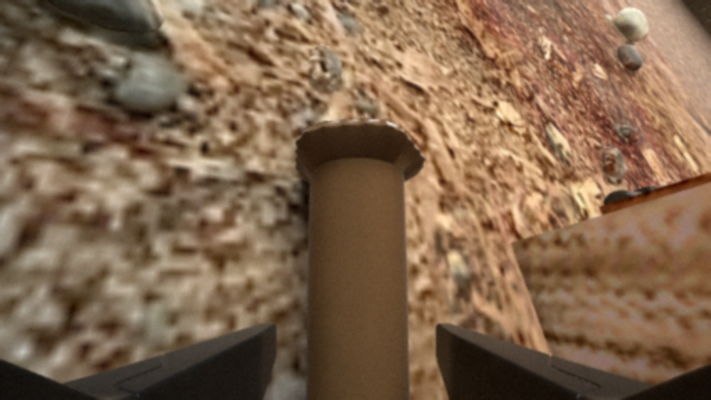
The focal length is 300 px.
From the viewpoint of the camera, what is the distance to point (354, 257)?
87mm

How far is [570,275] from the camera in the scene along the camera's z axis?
0.091m

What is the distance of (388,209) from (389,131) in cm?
2.5

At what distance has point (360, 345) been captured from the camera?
0.080 meters

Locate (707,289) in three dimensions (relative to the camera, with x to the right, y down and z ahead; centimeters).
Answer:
(8.0, 2.0, 6.7)

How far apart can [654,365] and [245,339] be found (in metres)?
0.101

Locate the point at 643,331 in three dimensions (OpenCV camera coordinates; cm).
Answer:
(7.5, 3.4, 7.7)

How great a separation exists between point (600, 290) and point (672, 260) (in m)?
0.018

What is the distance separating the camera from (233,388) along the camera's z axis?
0.200ft

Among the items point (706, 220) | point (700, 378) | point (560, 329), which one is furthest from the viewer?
point (560, 329)

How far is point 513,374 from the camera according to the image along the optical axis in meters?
0.050

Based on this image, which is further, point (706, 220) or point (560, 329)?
point (560, 329)

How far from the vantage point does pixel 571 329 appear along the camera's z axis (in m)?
0.091

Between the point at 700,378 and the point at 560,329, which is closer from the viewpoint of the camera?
the point at 700,378

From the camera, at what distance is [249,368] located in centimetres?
6.7

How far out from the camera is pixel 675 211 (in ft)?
0.237

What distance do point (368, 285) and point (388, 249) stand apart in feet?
0.042
